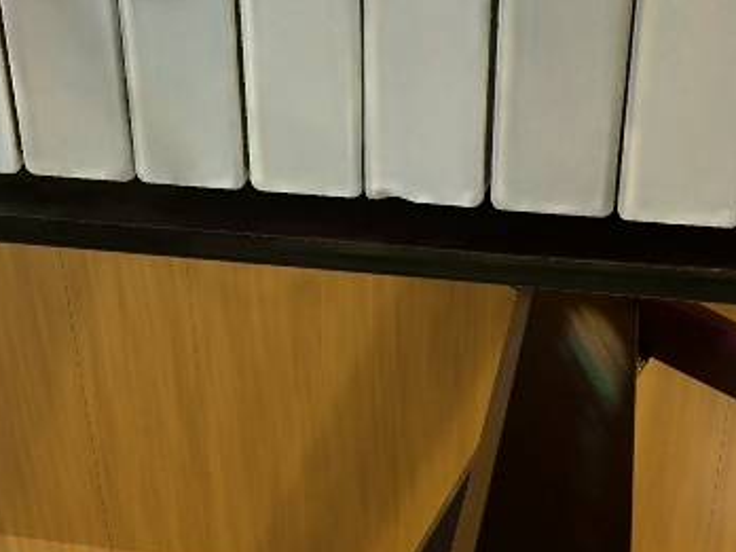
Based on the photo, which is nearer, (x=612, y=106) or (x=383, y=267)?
(x=612, y=106)

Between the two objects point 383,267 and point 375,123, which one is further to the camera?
point 383,267

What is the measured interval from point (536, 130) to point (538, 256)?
4.0 centimetres

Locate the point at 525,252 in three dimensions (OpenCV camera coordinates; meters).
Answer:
(0.033, -0.005, 0.228)

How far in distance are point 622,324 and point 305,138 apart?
672 mm

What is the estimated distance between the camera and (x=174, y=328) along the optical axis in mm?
1167

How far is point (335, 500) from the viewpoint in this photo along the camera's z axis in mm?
1219

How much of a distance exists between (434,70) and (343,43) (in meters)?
0.017

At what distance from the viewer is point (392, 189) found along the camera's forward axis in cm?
20.7

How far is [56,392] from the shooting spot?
1244 millimetres

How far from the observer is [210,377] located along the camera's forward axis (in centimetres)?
118.4

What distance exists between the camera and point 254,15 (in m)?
0.200

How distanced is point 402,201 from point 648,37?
6.6 cm

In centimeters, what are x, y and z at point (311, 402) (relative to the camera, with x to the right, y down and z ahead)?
(-5.9, 13.6, 116.8)

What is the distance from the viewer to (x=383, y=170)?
0.206 metres

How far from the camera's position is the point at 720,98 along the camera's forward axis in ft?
0.608

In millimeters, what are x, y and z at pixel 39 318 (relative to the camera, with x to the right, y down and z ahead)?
(-355, 46, 1203)

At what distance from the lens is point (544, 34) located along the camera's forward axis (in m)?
0.189

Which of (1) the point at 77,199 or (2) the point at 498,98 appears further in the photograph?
(1) the point at 77,199

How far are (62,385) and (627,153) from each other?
1.123 metres

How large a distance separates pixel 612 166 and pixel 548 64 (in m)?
0.022
